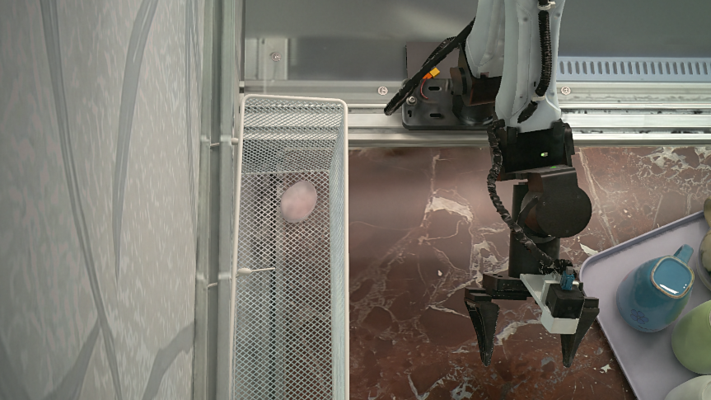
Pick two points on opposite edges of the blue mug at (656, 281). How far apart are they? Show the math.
True size ≈ 8.4 cm
Edges: (646, 261), (675, 319)
Size in the image = √((675 − 646)² + (319 − 261)²) = 65 px
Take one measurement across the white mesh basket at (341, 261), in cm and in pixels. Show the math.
True size ≈ 10.3 cm
Edges: (230, 284), (348, 284)
Size in the image = 348 − 230 = 118 px
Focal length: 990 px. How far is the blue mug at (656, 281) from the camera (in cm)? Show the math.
Depth = focal length × true size ÷ size in the image = 990 × 8.4 ÷ 65 = 127.9 cm
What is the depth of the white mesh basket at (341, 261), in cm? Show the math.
Depth = focal length × true size ÷ size in the image = 990 × 10.3 ÷ 118 = 86.4 cm
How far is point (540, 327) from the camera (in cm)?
126.5
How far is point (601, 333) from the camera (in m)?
1.270
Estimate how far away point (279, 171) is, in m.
1.096
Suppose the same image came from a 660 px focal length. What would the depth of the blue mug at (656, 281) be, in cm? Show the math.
Depth = focal length × true size ÷ size in the image = 660 × 8.4 ÷ 65 = 85.3 cm
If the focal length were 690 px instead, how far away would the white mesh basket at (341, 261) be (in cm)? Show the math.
Depth = focal length × true size ÷ size in the image = 690 × 10.3 ÷ 118 = 60.2 cm
